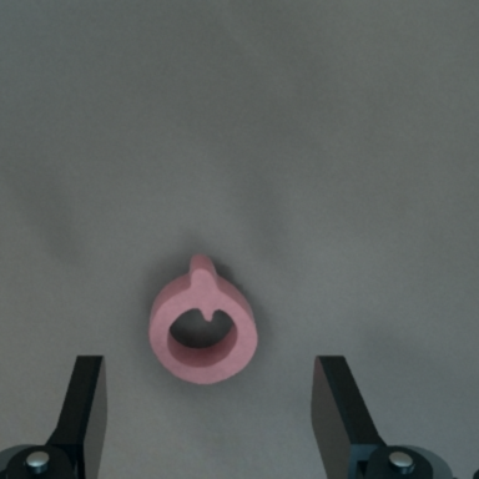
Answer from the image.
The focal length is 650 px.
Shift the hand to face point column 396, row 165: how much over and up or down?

Right: 0.056 meters; up: 0.050 meters.

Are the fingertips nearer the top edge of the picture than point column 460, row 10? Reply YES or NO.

NO.

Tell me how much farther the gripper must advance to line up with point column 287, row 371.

0.035 meters.

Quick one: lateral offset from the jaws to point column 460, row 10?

Right: 0.068 meters.

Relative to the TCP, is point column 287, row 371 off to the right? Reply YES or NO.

YES.

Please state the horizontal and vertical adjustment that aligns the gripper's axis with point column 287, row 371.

Right: 0.028 meters; down: 0.020 meters.

